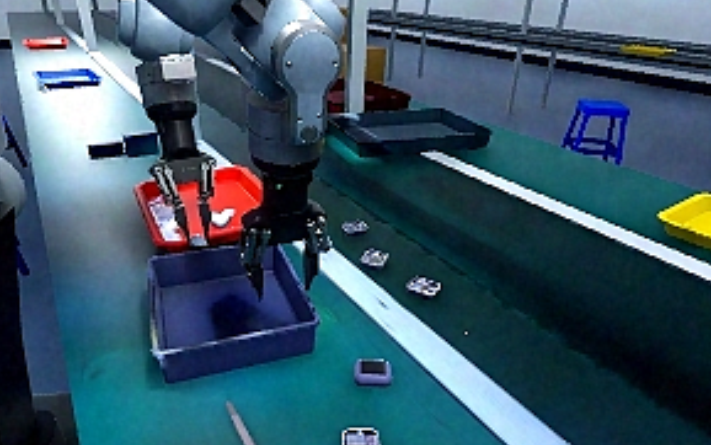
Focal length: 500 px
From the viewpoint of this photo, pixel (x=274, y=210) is 0.508 metres away.
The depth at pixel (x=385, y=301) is 0.727 metres.
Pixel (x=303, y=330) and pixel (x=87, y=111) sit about 1.479 metres from each other.
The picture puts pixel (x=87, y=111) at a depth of 1.686 metres.
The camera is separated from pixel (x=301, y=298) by 0.657 metres.
